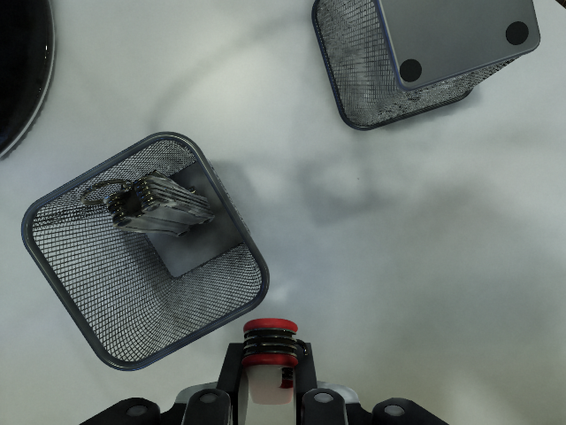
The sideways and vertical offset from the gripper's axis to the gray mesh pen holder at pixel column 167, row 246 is 0.080 m left and 0.014 m up.
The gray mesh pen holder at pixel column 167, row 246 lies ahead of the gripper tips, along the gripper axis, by 0.162 m.
